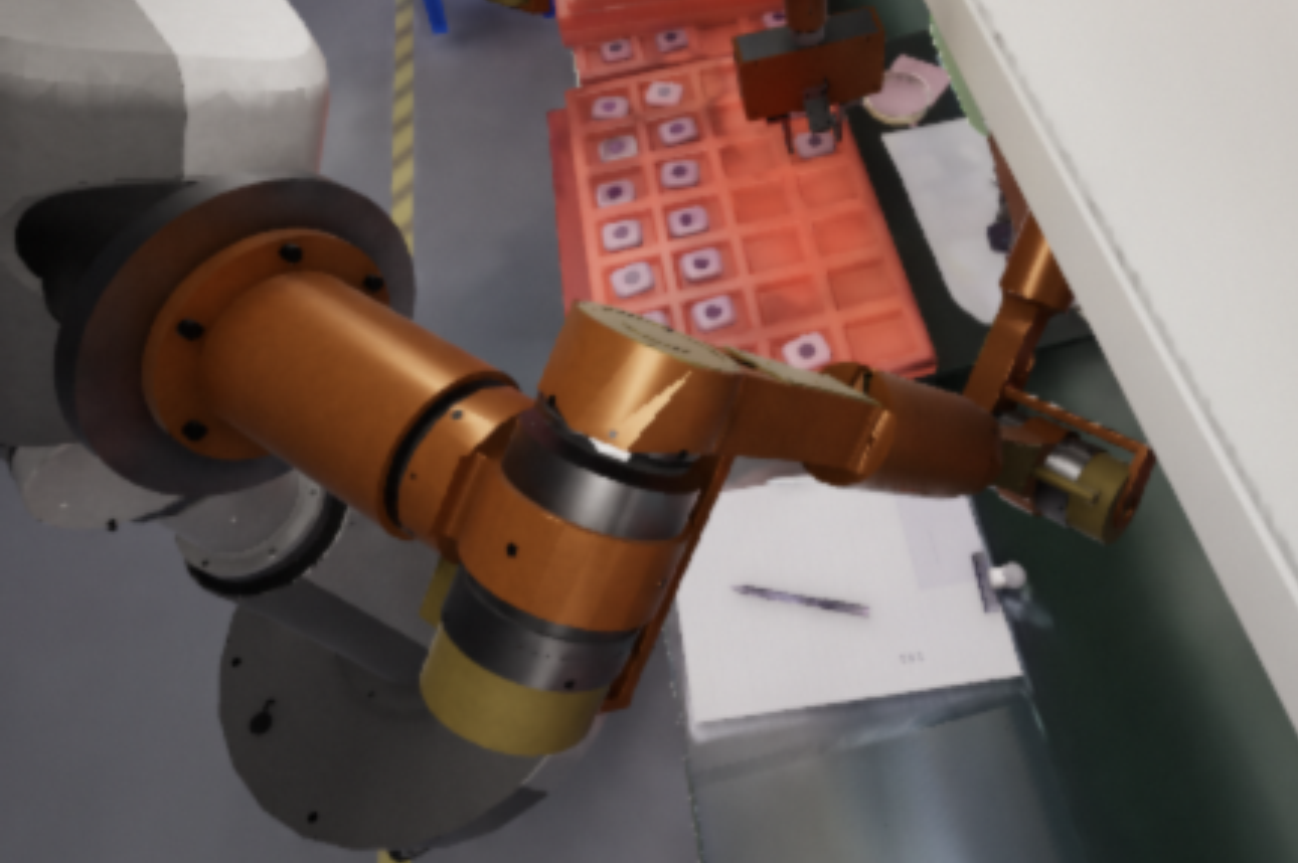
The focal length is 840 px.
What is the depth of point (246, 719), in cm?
112.4
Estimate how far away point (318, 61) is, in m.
0.444
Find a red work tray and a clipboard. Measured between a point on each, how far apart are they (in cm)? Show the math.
Red work tray: pixel (798, 245), depth ≈ 94.4 cm
Clipboard: pixel (759, 662), depth ≈ 76.3 cm
Gap across the image ≈ 39.7 cm
Depth gap = 94.4 − 76.3 = 18.1 cm
Distance = √(gap across the image² + depth gap²) = √(39.7² + 18.1²) = 43.6 cm
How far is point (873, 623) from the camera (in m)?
0.778
